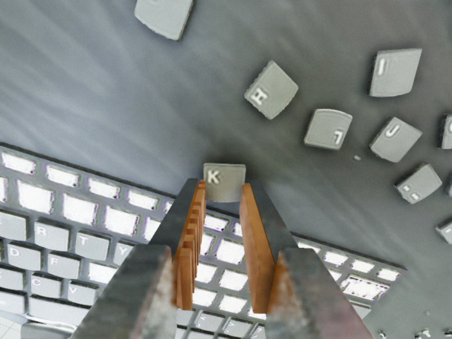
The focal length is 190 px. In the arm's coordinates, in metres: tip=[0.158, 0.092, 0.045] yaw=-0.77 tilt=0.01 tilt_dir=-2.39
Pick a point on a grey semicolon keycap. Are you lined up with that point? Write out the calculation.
Grey semicolon keycap: at (420, 178)
Spot straight below the gripper: (223, 183)
Gap right in the picture ≈ 0.088 m
Gap up in the picture ≈ 0.007 m
Picture right, in the arm's axes = (cos(yaw), sin(yaw)) = (cos(-0.77), sin(-0.77)) = (0.718, -0.696)
Picture up, in the arm's axes = (-sin(yaw), cos(yaw)) = (0.696, 0.718)
Move = gap right × picture right + gap up × picture up = 0.088 × (0.718, -0.696) + 0.007 × (0.696, 0.718) = (0.068, -0.056) m
New position = tip + move = (0.158, 0.092) + (0.068, -0.056) = (0.226, 0.036) m
Length of the move = √(0.068² + (-0.056)²) = 0.088 m
Lined up (within 0.02 m)? 0.088 ≥ 0.02, so no
